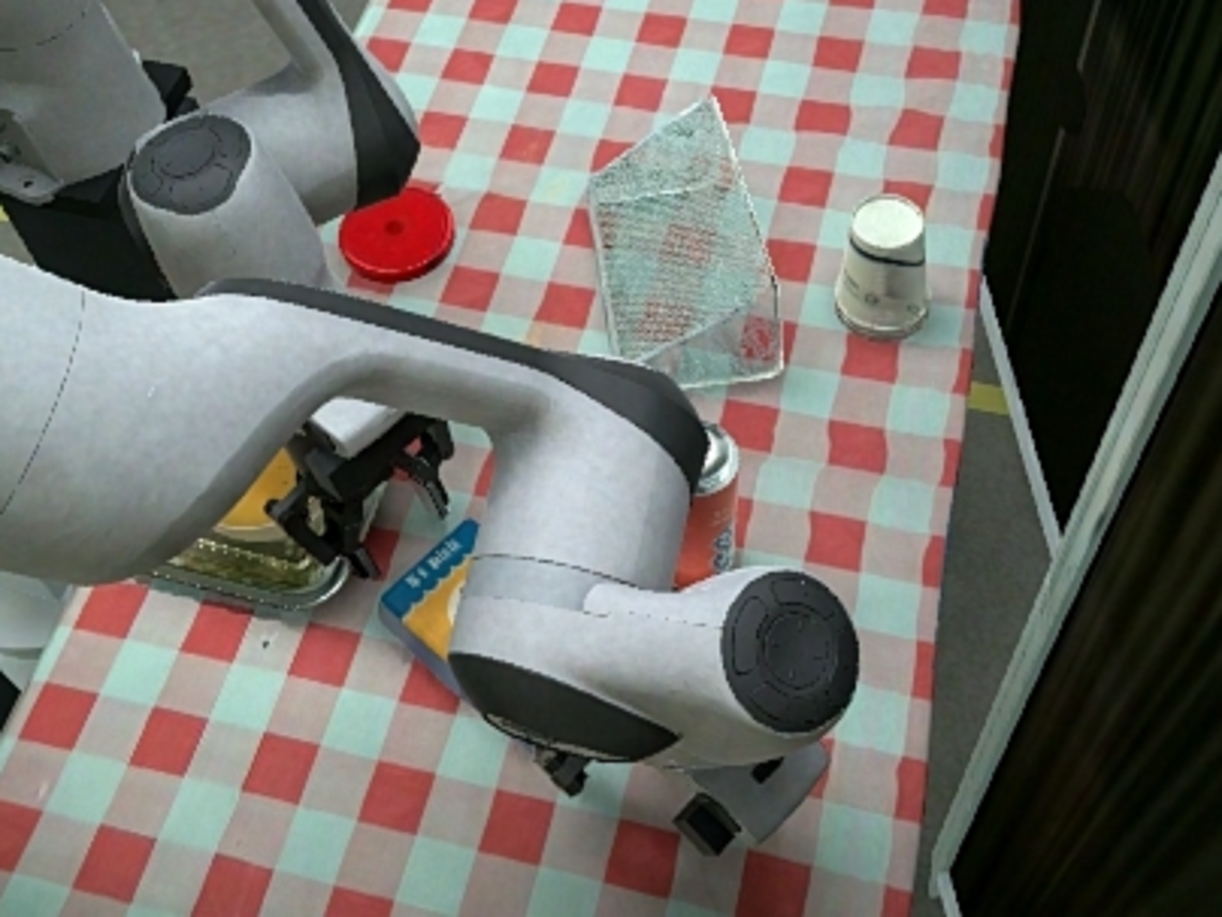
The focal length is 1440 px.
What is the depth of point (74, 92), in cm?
118.6
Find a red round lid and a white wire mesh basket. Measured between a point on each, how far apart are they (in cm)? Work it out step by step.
Red round lid: pixel (428, 222), depth ≈ 119.3 cm
White wire mesh basket: pixel (618, 177), depth ≈ 115.4 cm
Gap in the image plane ≈ 16.1 cm
Depth gap = 119.3 - 115.4 = 3.9 cm
Straight-line distance = √(gap in the image plane² + depth gap²) = √(16.1² + 3.9²) = 16.6 cm
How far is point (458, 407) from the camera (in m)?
0.641
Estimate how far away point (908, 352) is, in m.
1.101
